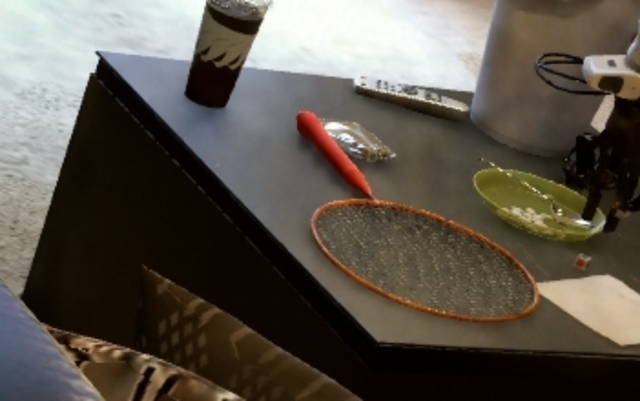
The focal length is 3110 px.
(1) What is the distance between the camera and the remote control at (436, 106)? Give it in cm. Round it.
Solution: I'd estimate 435 centimetres.
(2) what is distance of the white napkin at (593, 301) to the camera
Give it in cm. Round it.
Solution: Around 390 centimetres.
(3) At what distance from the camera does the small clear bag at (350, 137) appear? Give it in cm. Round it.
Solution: Looks like 412 centimetres.
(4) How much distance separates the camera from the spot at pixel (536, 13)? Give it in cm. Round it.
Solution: 427 centimetres.
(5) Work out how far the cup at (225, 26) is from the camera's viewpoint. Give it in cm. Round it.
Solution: Close to 406 centimetres.
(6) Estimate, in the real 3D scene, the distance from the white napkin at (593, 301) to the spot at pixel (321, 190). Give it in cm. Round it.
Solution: About 37 centimetres, straight-line.
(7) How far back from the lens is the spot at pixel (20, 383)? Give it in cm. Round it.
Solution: Around 233 centimetres.
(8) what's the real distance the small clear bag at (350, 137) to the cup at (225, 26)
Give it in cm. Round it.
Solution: Roughly 23 centimetres in a straight line.
